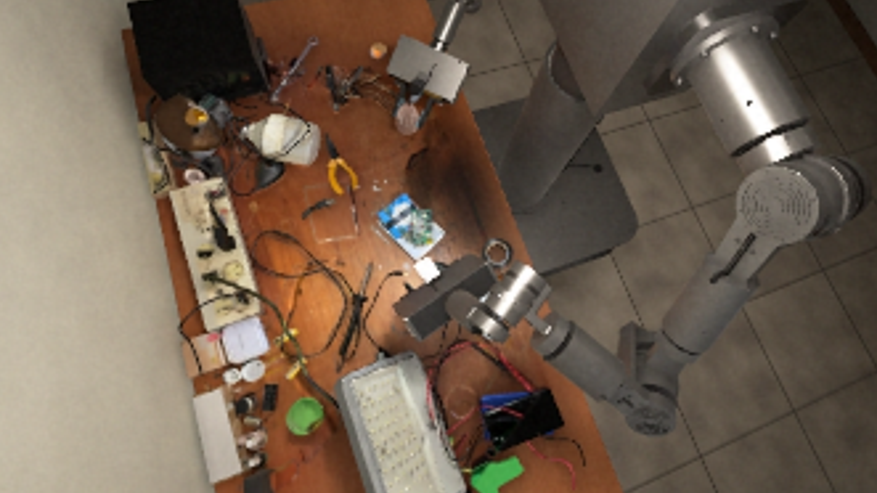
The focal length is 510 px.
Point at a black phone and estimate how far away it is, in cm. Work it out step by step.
Position in the image: (512, 417)
Endpoints: (487, 434), (558, 405)
Apparent size = √((558 - 487)² + (434 - 405)²) = 77 px
True size ≈ 14.7 cm
Distance from the camera = focal length · true size / apparent size = 510 · 14.7 / 77 = 97.4 cm
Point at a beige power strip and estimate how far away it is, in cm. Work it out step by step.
Position in the image: (194, 197)
Endpoints: (196, 182), (236, 323)
Apparent size = √((236 - 196)² + (323 - 182)²) = 147 px
True size ≈ 29.3 cm
Distance from the camera = focal length · true size / apparent size = 510 · 29.3 / 147 = 101.7 cm
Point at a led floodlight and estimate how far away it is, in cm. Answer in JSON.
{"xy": [406, 486], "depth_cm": 81.7}
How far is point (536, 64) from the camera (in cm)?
216.3
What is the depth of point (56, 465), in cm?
54.1
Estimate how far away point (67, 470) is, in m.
0.554
